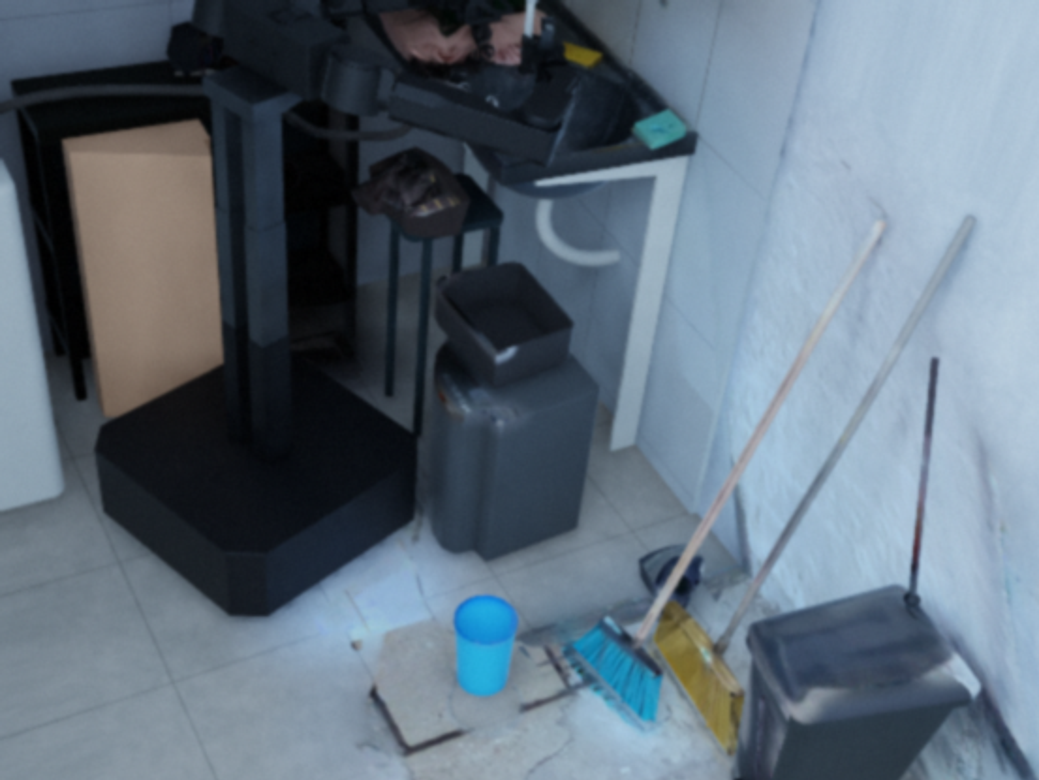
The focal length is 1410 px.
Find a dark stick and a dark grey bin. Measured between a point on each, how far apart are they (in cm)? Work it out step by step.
Dark stick: pixel (914, 598), depth: about 289.6 cm
Dark grey bin: pixel (838, 692), depth: about 274.0 cm
Offset across the image: about 24.5 cm
Depth offset = 289.6 - 274.0 = 15.6 cm
Distance = sqrt(offset across the image^2 + depth offset^2) = sqrt(24.5^2 + 15.6^2) = 29.0 cm
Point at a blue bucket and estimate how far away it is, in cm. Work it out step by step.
Position in the image: (485, 628)
Edges: (485, 596), (485, 694)
Size in the image = 694 - 596 = 98 px
Actual size: about 22.7 cm
Depth = focal length * actual size / size in the image = 1410 * 22.7 / 98 = 326.6 cm
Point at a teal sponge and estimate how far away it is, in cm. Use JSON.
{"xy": [658, 136], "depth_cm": 328.7}
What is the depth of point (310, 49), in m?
2.77
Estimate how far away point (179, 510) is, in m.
3.27
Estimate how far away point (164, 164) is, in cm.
336.4
